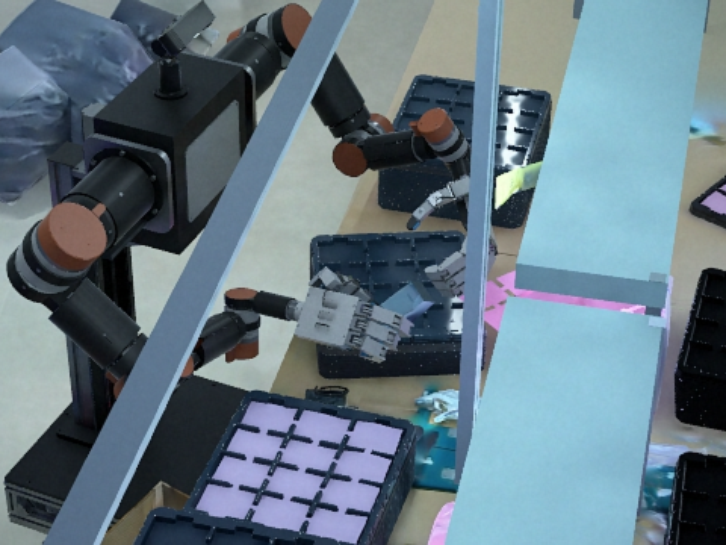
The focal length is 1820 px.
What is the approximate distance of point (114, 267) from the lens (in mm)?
3994

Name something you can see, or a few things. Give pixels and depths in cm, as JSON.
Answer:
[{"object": "black trays", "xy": [413, 373], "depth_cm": 381.1}]

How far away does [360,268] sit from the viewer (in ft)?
13.032

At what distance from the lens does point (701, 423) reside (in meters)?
3.691

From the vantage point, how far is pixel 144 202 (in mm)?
3522

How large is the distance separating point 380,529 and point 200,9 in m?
1.072

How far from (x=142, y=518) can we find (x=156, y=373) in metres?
2.076

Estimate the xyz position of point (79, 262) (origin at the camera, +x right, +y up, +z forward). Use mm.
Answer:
(-518, 18, 3318)

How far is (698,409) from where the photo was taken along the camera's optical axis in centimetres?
367.5

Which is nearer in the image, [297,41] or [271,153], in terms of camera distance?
[271,153]

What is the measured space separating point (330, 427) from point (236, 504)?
0.912 feet

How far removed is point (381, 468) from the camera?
3402mm

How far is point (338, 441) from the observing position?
11.364ft

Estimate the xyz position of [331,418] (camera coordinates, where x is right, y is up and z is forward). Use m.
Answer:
(-0.060, -0.282, 3.515)

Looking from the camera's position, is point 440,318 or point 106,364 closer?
point 106,364

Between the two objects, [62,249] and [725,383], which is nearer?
[62,249]

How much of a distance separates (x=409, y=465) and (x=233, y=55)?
3.248 feet

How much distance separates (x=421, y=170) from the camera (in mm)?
4235
